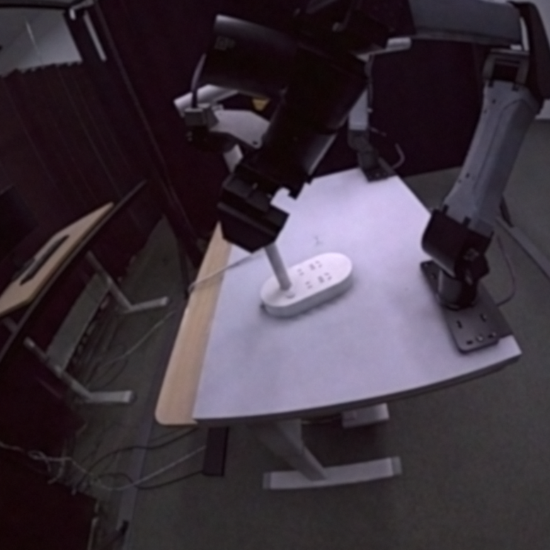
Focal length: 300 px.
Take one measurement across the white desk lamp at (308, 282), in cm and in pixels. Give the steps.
Physical size ≈ 15.6 cm
Edge pixels: (268, 279), (350, 286)
Size in pixels = √((350 − 268)² + (286 − 279)²) = 82 px
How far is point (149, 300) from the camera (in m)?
1.96
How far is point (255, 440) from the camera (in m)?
1.00
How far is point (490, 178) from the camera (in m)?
0.27
